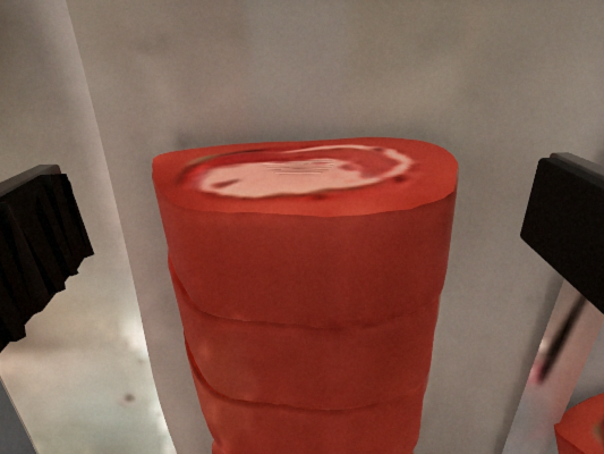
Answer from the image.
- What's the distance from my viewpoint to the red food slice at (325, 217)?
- Judging by eye, the red food slice at (325, 217) is 3.2 inches from the camera.
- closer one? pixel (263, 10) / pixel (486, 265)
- Of pixel (263, 10) and pixel (486, 265), the camera is closer to pixel (263, 10).
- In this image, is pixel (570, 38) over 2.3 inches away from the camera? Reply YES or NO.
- YES
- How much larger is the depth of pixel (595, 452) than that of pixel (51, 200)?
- Depth-wise, pixel (595, 452) exceeds pixel (51, 200) by 4.3 inches.
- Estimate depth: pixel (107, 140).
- In camera coordinates, pixel (107, 140) has a depth of 5.6 inches.
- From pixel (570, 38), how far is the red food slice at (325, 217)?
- The actual distance between pixel (570, 38) and the red food slice at (325, 217) is close to 4.7 inches.
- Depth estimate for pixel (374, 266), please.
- Measured from the camera, pixel (374, 266) is 3.4 inches away.
